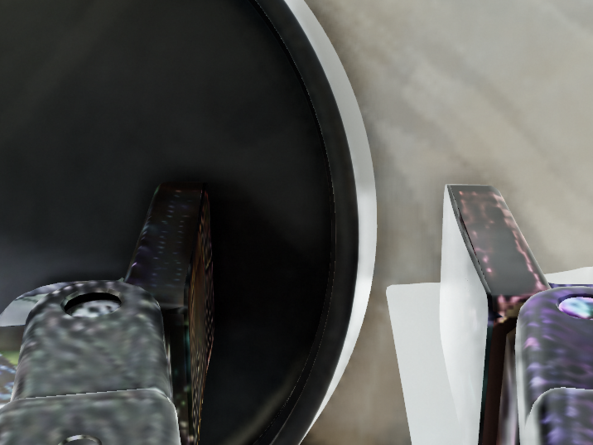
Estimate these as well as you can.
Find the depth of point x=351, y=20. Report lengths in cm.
14.8cm.
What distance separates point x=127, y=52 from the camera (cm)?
13.8cm.
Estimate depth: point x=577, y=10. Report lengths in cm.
14.8cm.
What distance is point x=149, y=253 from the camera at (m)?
0.106m.
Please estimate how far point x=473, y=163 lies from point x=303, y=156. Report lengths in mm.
33mm.
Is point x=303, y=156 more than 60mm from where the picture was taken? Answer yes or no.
Yes.
